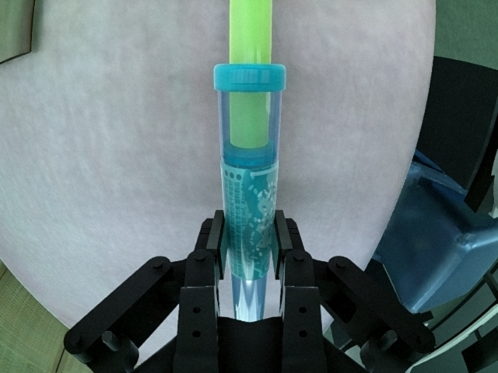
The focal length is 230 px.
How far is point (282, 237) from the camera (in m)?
0.107
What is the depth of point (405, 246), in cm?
32.2
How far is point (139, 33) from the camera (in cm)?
10.5
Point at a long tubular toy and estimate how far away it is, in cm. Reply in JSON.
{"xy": [247, 124], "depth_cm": 8.5}
